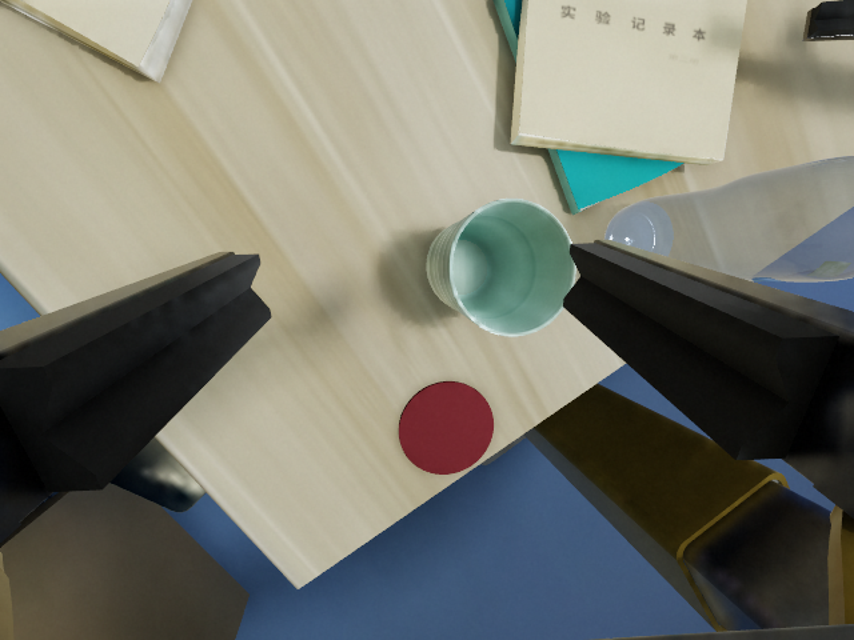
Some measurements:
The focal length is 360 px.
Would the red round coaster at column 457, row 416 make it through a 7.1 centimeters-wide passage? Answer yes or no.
No
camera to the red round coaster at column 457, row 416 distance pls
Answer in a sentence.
It's about 34.0 centimeters away.
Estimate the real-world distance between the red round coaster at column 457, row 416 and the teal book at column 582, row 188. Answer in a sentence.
It's about 23.3 centimeters.
